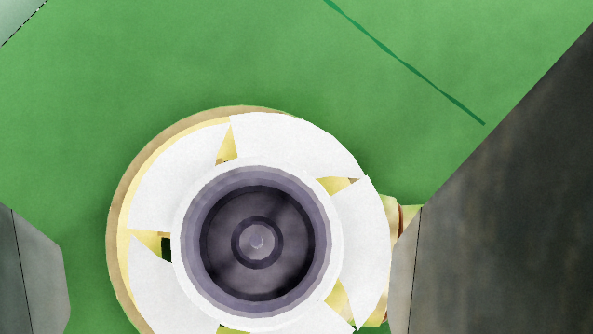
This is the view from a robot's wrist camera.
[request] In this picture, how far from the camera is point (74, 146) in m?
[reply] From the lens, point (74, 146) is about 0.138 metres away.
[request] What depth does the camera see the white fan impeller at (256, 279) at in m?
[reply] The distance from the camera to the white fan impeller at (256, 279) is 0.103 metres.
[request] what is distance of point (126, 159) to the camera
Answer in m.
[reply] The distance from the camera to point (126, 159) is 0.138 metres.
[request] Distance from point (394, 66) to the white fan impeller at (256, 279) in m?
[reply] The estimated distance from point (394, 66) to the white fan impeller at (256, 279) is 0.062 metres.
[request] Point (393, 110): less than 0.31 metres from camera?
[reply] Yes
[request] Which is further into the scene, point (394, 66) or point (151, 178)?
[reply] Looking at point (394, 66) and point (151, 178), the one further back is point (394, 66).
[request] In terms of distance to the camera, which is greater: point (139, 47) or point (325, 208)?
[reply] Of point (139, 47) and point (325, 208), the one sitting further away is point (139, 47).
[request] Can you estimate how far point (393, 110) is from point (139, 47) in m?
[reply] Point (393, 110) lies at a distance from point (139, 47) of about 0.056 metres.
